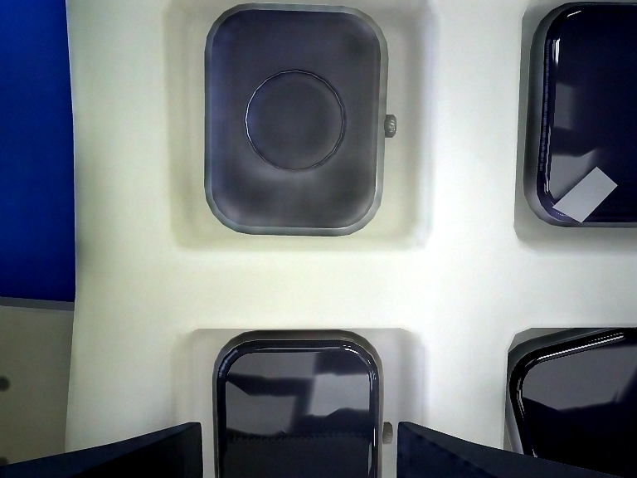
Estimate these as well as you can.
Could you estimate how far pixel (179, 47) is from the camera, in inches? Pixel (179, 47) sits about 4.8 inches away.
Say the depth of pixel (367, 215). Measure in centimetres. It's 12.3 centimetres away.
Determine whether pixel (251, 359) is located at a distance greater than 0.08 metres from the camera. Yes
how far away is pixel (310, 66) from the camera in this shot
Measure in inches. 4.6 inches.
